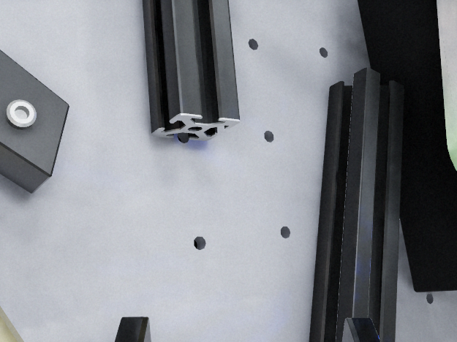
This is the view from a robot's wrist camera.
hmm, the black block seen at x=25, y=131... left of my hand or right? Left
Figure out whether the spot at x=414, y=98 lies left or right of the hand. Right
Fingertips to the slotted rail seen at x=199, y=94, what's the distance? 84 mm
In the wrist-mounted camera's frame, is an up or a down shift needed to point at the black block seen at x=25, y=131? Up
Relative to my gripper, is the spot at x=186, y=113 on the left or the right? Left
